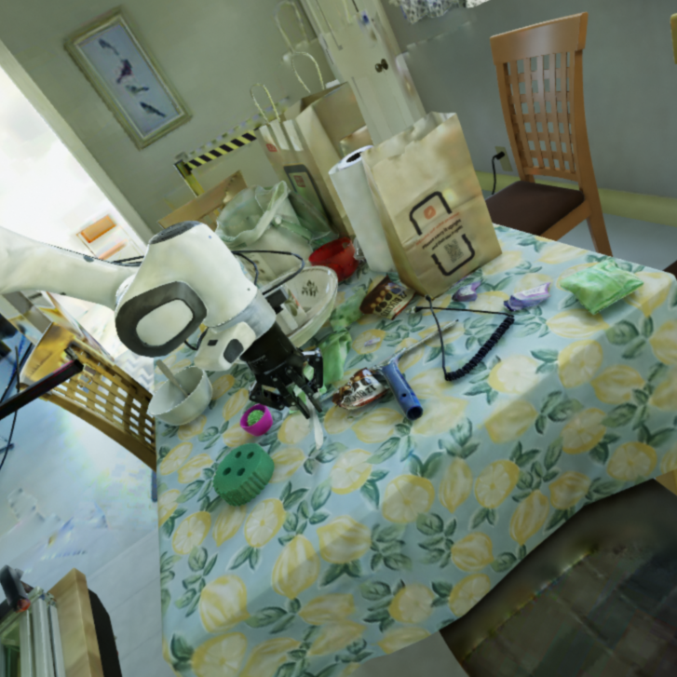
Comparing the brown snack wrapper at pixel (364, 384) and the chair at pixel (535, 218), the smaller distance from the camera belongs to the brown snack wrapper.
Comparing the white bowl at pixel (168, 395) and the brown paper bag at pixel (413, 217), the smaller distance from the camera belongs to the brown paper bag.
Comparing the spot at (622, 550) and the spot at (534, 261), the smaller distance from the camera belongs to the spot at (622, 550).
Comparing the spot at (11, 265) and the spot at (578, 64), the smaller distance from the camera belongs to the spot at (11, 265).
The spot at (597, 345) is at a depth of 703 millimeters.
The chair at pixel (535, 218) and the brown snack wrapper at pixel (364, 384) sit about 1016 millimeters from each other.
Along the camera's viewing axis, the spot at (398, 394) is 768 millimeters out.
